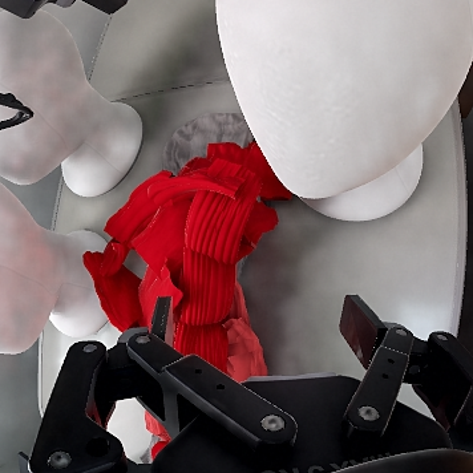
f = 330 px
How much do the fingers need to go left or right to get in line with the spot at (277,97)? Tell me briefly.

For the spot at (277,97): 9 millimeters to the right.

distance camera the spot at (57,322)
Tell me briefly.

Looks like 438 millimeters.

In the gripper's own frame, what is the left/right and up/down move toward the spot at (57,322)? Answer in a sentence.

To center the spot at (57,322) on the tool axis, the gripper moves 247 millimeters to the left and 149 millimeters down.

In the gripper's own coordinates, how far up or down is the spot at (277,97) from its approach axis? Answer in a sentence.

Offset is 105 millimeters up.

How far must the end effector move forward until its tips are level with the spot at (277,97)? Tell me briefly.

10 millimeters forward.

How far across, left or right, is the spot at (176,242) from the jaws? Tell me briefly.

Looks like 54 millimeters to the left.

